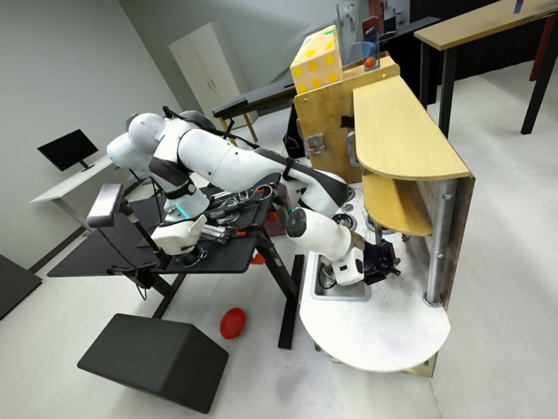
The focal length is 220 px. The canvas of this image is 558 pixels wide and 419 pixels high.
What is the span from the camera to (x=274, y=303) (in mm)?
1385

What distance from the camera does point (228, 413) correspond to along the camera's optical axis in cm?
103.8

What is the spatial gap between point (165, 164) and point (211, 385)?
3.654 ft

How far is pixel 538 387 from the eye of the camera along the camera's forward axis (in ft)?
2.570

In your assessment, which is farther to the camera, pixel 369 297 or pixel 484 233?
pixel 484 233

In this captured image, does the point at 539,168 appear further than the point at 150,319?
Yes

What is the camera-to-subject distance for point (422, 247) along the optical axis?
71.3cm

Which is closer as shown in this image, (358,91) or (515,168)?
(358,91)

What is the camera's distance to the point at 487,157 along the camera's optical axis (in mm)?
1697

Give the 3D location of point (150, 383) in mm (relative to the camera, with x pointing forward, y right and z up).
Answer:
(871, -506, -681)

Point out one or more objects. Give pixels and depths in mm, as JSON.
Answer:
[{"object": "red plate", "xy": [234, 315], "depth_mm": 1386}, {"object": "translucent blue container", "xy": [374, 61], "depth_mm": 834}]

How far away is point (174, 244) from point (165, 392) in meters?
0.611

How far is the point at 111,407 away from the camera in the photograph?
1.242 m

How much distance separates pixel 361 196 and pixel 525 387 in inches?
34.81

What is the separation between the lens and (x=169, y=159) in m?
0.546

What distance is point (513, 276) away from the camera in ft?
3.477

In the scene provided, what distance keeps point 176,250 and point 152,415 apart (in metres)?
1.021

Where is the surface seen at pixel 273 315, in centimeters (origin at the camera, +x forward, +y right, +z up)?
(133.0, -3.4, -63.1)
